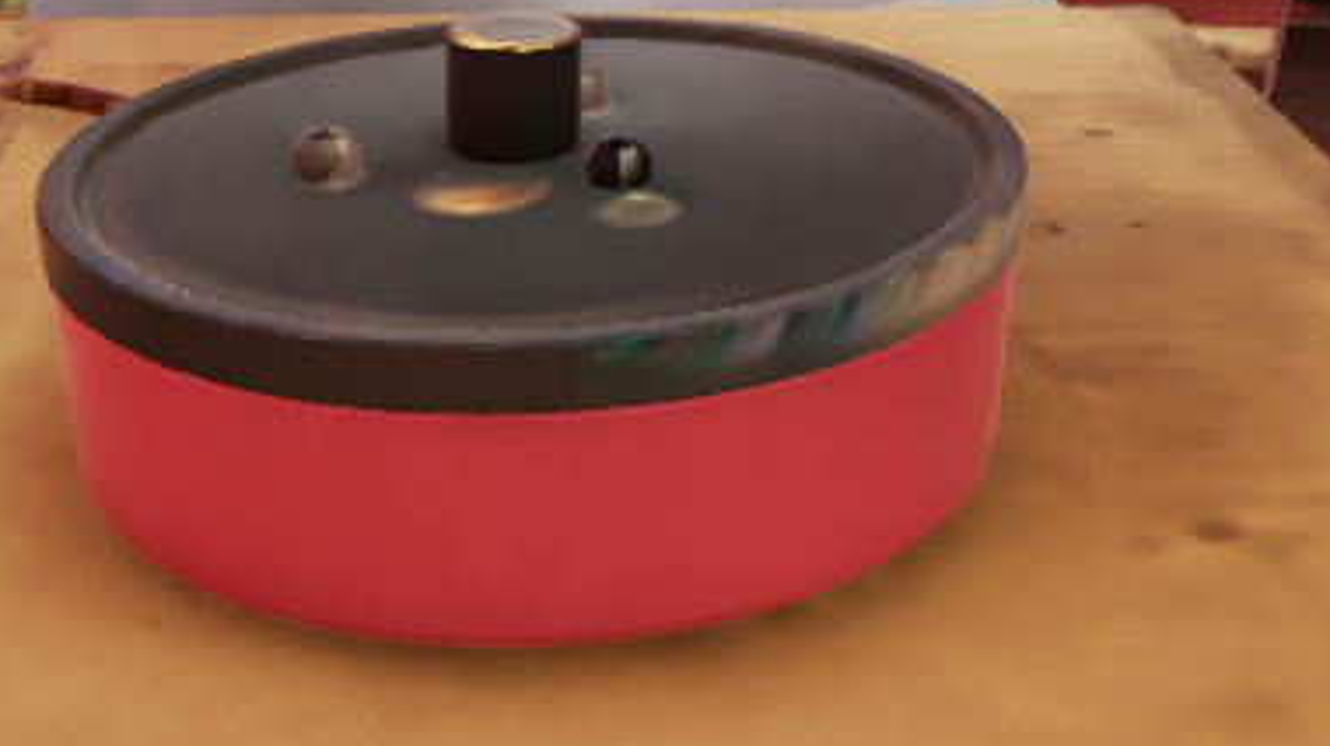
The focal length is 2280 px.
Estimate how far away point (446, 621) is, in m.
0.173
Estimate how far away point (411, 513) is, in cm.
17.0
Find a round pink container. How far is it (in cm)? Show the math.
Pixel: (901, 418)
Edges: (84, 478), (990, 445)
Apparent span = √((990 − 84)² + (478 − 445)²) = 907 px
True span ≈ 7.5 cm
Depth = focal length × true span ÷ apparent span = 2280 × 7.5 ÷ 907 = 18.9 cm
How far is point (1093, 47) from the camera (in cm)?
33.2
